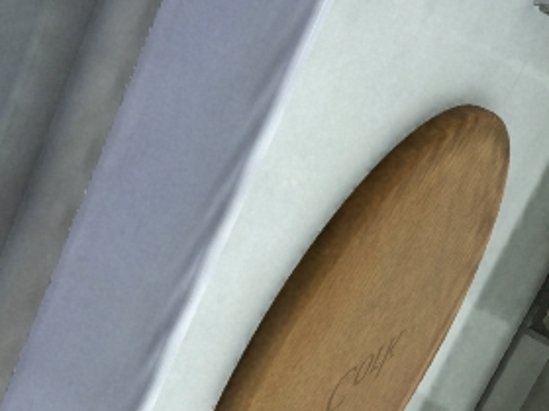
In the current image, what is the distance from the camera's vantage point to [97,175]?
25.5 cm

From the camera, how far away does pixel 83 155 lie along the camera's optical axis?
0.996ft

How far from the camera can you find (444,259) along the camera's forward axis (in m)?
0.384

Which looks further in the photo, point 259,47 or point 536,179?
point 536,179

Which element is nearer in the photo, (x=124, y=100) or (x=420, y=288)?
(x=124, y=100)

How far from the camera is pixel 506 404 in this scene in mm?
751

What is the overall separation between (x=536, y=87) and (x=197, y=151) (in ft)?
0.674

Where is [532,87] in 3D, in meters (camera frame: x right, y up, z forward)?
(0.092, 0.042, 0.408)

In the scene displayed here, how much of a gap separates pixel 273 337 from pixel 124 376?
4.5 centimetres

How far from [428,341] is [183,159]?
0.683 ft

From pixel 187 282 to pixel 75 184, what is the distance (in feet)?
0.239

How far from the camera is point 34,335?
264mm

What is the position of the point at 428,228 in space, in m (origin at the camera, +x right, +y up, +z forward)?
(0.047, -0.007, 0.347)

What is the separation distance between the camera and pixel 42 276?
0.311 metres

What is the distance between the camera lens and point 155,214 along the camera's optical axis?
0.815 feet

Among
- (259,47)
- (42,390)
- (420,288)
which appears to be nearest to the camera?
(259,47)

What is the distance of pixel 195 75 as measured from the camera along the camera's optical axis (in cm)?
24.3
